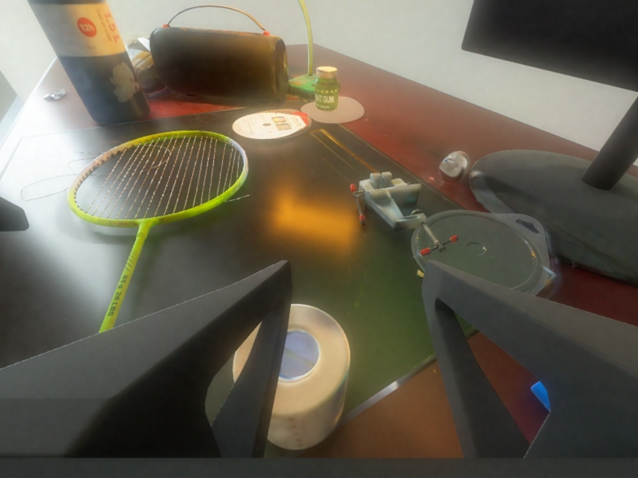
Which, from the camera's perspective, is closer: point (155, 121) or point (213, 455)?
point (213, 455)

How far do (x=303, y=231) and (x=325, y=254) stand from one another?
0.043m

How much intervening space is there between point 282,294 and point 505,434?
0.229 ft

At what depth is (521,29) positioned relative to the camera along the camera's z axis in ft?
1.061

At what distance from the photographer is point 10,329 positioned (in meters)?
0.233

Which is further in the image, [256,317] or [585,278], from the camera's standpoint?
[585,278]

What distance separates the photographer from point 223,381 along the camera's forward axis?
0.197m

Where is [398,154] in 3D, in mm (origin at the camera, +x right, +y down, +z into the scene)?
(129, -134, 438)

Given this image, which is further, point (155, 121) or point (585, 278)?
point (155, 121)

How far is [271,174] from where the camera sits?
39.7cm

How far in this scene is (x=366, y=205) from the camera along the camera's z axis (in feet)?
1.051

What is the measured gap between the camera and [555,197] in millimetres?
310

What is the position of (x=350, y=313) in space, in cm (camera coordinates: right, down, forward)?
(2.8, 6.2, 23.1)

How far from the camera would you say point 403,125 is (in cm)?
52.6

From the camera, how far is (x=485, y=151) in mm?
444

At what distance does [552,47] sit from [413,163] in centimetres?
20.0

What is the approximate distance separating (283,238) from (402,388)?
17.9cm
